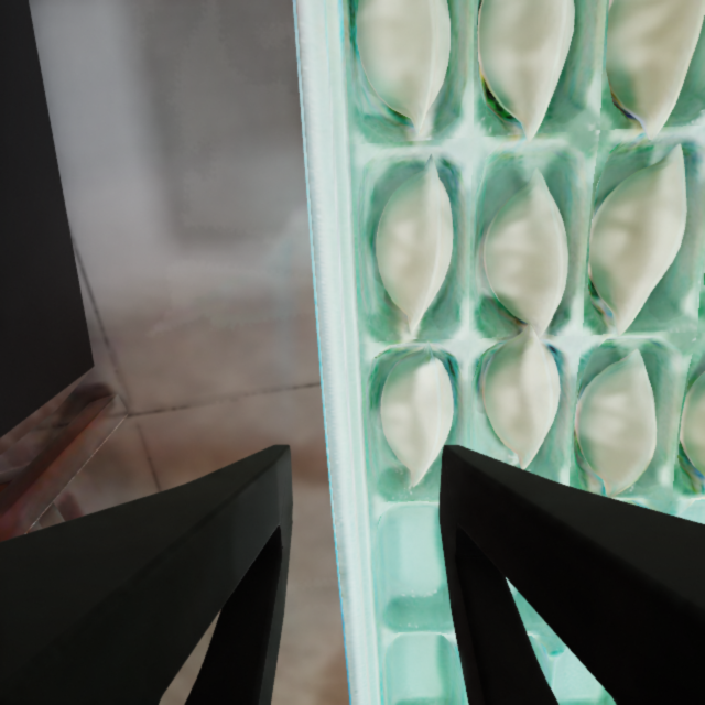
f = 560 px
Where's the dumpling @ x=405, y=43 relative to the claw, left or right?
Right for the dumpling @ x=405, y=43.

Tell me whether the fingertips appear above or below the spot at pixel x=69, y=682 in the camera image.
The fingertips appear above the spot at pixel x=69, y=682 in the camera image.

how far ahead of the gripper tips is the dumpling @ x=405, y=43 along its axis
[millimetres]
Still 87 millimetres.

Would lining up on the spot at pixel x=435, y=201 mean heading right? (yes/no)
yes

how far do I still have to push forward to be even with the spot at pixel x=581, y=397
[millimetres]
98 millimetres in the pointing direction.

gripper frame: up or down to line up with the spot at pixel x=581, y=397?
It's down.

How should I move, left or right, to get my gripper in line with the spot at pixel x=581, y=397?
Going by the photo, right.

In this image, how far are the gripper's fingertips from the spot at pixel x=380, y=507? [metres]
Roughly 0.12 metres.

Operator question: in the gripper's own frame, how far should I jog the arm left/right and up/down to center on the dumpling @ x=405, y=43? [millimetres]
Move 12 millimetres right and 80 millimetres up.

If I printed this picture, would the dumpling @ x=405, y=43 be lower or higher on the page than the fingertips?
In the picture, the dumpling @ x=405, y=43 appears higher than the fingertips.

